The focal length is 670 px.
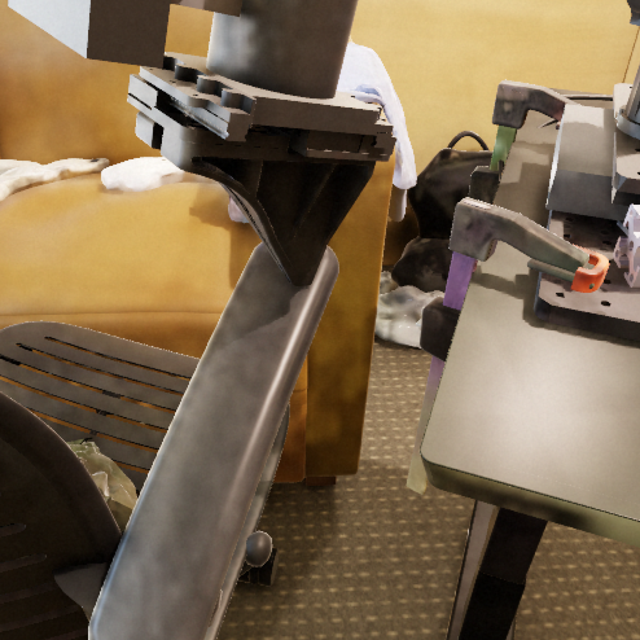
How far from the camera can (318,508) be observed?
1.19 m

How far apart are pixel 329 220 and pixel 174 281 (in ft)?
2.03

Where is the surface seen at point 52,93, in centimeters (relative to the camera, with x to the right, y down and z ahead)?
(-48.4, -40.8, 121.0)

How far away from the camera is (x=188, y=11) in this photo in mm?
1182

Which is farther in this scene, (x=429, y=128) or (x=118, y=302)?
(x=429, y=128)

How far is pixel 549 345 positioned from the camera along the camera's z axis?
0.40m

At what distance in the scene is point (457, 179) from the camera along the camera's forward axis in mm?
1544

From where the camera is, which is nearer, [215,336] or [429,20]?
[215,336]

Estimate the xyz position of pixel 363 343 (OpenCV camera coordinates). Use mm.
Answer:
(61, 35, 959)

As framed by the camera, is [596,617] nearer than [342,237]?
No

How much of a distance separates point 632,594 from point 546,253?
0.89 m

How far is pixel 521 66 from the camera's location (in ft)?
5.10

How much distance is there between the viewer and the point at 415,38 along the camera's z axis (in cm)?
149.1

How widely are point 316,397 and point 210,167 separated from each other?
764 millimetres

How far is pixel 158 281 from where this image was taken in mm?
926

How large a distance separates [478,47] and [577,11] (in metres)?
0.21

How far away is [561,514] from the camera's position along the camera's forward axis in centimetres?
31.3
